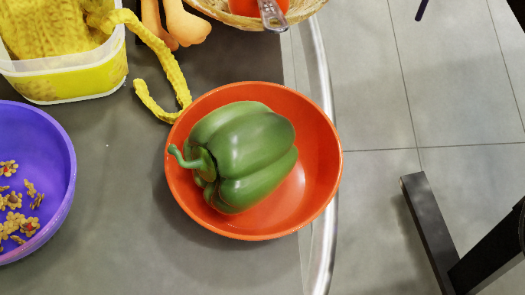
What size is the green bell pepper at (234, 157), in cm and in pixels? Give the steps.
Real span ≈ 8.8 cm
Opposite edges: (198, 186), (286, 117)
Span in pixels = √((286 - 198)² + (186 - 117)²) = 112 px
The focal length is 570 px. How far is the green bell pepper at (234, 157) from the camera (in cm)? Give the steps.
Distance = focal length × real span / span in pixels = 570 × 8.8 / 112 = 44.8 cm
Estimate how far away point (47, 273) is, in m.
0.447
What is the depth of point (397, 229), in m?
1.394
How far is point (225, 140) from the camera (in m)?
0.408
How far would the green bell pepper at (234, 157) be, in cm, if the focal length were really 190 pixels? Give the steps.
Distance = focal length × real span / span in pixels = 190 × 8.8 / 112 = 14.9 cm
